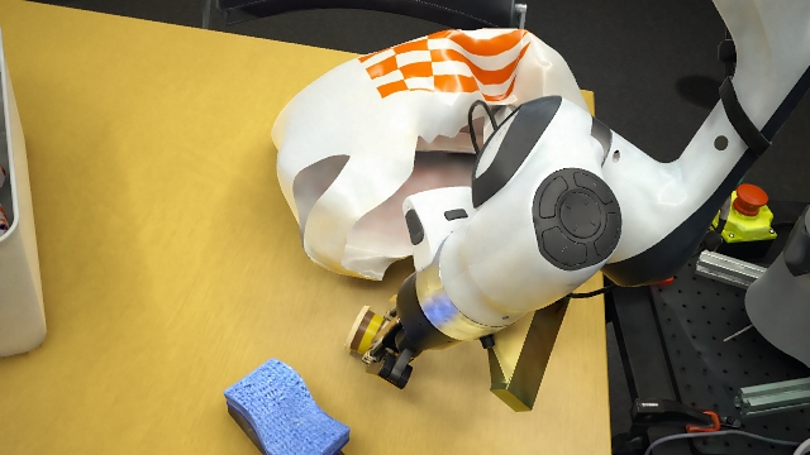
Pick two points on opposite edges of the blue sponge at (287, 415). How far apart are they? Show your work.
Real span ≈ 6.4 cm
Edge pixels: (259, 442), (310, 394)
Span in the image = √((310 - 259)² + (442 - 394)²) = 70 px
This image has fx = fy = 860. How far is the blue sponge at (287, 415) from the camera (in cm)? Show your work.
Depth = focal length × real span / span in the image = 860 × 6.4 / 70 = 78.6 cm
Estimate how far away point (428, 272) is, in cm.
68.9
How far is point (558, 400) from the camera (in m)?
0.876
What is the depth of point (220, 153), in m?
1.103
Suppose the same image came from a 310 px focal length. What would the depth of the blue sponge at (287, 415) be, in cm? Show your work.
Depth = focal length × real span / span in the image = 310 × 6.4 / 70 = 28.3 cm
